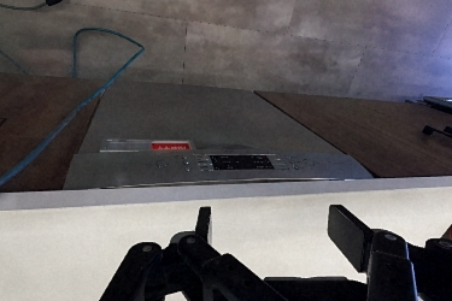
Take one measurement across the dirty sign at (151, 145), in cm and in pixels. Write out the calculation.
True size ≈ 17.6 cm
Opposite edges: (100, 145), (195, 145)
Size in pixels = 195 - 100 = 95 px
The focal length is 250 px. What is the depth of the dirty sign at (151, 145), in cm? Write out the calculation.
Depth = focal length × true size / size in pixels = 250 × 17.6 / 95 = 46.3 cm
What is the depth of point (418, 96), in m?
1.50
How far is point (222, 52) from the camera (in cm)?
109.0
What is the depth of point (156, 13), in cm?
95.7
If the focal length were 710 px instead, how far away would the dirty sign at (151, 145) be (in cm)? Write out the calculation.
Depth = focal length × true size / size in pixels = 710 × 17.6 / 95 = 131.5 cm
